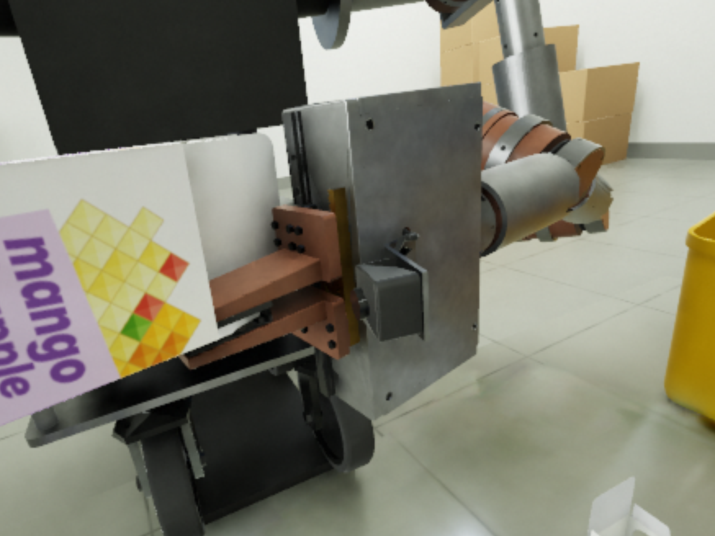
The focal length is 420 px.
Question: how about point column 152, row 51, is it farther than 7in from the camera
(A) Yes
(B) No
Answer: A

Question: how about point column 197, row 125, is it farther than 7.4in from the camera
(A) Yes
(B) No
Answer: A

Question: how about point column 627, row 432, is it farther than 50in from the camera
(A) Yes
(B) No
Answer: B

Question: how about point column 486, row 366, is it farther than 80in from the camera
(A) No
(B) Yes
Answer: A

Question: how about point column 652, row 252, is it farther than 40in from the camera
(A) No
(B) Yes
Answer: B

